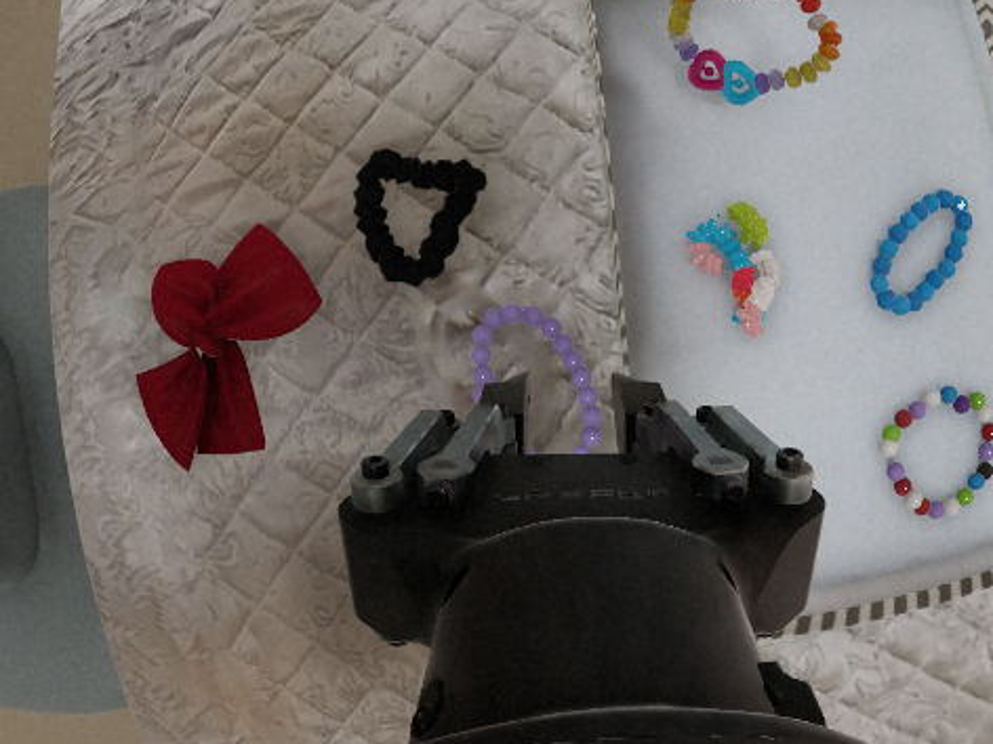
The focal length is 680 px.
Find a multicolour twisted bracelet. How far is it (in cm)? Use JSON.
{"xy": [750, 299], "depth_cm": 29.8}
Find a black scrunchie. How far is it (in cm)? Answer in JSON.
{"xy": [379, 240], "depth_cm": 30.5}
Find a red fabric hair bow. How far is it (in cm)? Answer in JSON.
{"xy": [207, 385], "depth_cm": 29.7}
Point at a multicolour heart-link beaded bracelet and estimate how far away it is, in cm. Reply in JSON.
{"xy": [686, 49], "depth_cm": 27.8}
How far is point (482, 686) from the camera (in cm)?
6.5
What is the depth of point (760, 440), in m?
0.13
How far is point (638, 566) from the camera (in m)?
0.08
